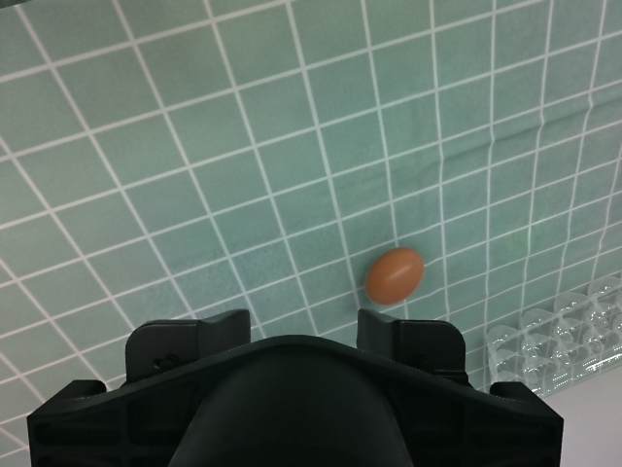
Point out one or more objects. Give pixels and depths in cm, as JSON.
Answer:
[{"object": "brown egg", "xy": [396, 270], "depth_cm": 28.3}]

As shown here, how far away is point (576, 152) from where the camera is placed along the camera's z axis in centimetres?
31.9

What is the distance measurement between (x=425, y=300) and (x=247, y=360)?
0.30 meters

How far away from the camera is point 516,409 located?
0.09 metres

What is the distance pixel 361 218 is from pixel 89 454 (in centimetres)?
23.5

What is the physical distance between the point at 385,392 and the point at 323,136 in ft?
0.65

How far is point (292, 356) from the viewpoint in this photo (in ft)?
0.29

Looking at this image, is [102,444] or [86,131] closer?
[102,444]

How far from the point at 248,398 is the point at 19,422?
0.35m

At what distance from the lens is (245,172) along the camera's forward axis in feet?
0.83

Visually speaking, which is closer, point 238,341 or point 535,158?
point 238,341

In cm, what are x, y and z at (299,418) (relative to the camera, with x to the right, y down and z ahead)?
(-0.2, 3.4, 6.4)

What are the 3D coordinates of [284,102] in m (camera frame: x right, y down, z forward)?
(-0.018, -0.089, 0.237)

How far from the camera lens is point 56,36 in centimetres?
19.2

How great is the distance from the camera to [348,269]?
12.42 inches

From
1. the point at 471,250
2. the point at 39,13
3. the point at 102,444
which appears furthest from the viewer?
the point at 471,250

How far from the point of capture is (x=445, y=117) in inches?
10.59

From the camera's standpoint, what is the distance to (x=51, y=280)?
25.3 cm
